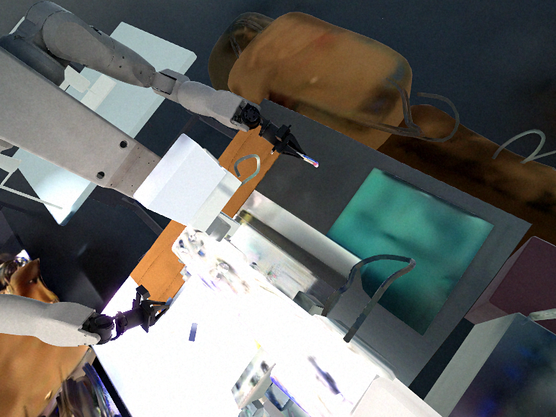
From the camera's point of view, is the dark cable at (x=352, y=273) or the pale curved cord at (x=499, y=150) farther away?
the pale curved cord
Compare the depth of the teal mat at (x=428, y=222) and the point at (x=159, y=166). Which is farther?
the teal mat at (x=428, y=222)
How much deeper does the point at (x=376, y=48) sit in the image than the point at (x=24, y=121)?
about 63.3 centimetres
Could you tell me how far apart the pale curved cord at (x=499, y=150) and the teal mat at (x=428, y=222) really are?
about 62.7 centimetres
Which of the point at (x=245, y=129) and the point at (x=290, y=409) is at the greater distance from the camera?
the point at (x=245, y=129)
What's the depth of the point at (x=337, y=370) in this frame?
about 62.5 centimetres
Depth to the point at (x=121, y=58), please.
about 103.5 centimetres
